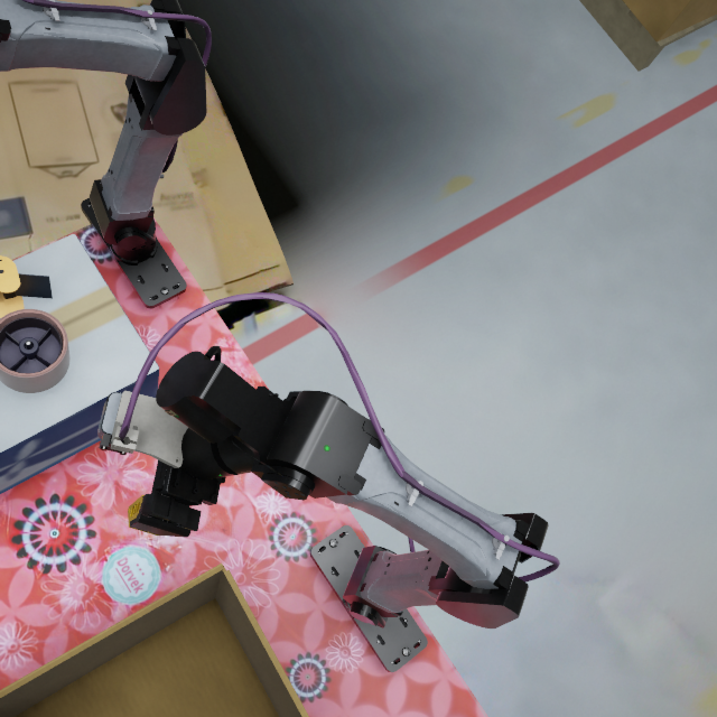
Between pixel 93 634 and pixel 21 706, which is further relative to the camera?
pixel 93 634

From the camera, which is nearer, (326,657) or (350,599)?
(350,599)

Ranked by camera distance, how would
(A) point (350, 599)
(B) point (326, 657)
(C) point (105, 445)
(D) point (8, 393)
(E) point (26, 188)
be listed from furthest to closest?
(E) point (26, 188) → (B) point (326, 657) → (A) point (350, 599) → (D) point (8, 393) → (C) point (105, 445)

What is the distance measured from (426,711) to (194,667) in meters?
0.32

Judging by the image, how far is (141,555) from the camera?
1.14 metres

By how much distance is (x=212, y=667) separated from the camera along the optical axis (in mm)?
1107

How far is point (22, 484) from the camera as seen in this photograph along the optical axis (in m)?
1.14

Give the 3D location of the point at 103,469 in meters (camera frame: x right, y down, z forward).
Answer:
(-0.350, 0.153, 1.169)

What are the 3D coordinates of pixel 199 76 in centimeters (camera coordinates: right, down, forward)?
(-16.8, -29.8, 90.1)

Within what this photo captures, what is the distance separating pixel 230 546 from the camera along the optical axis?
1173mm

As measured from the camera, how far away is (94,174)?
1897 mm

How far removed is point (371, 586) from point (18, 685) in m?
0.40

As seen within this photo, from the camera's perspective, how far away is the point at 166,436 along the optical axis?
782 mm

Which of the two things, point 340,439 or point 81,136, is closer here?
point 340,439

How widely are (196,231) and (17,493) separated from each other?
0.94 m

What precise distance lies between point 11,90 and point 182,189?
16.78 inches

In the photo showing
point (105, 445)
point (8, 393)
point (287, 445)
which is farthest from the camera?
point (8, 393)

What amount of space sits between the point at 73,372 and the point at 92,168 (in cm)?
101.8

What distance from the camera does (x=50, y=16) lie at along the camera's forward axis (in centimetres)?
79.6

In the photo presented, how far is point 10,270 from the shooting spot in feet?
3.21

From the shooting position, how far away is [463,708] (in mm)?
1170

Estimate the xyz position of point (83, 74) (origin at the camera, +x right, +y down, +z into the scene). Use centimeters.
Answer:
(-64.1, -66.2, 198.5)

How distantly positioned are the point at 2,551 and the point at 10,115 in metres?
1.14
